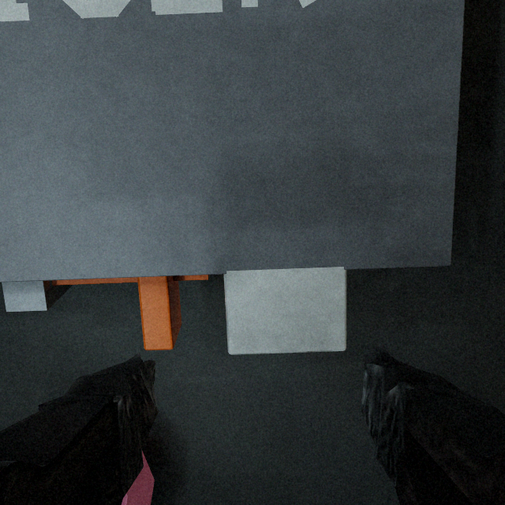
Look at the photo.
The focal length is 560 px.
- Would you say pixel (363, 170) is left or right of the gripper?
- Right.
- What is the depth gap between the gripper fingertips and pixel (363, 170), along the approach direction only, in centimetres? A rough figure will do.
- 3 cm.
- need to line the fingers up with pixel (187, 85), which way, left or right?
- Left.
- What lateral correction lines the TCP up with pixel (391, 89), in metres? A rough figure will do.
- Right by 0.04 m.
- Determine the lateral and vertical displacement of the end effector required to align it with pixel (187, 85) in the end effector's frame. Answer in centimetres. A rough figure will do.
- Left by 2 cm and up by 7 cm.
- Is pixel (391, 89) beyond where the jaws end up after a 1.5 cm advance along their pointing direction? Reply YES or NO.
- YES.
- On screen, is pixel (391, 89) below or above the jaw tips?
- Above.
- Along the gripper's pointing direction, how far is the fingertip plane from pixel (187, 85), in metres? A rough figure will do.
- 0.03 m.
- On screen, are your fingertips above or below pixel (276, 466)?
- Above.
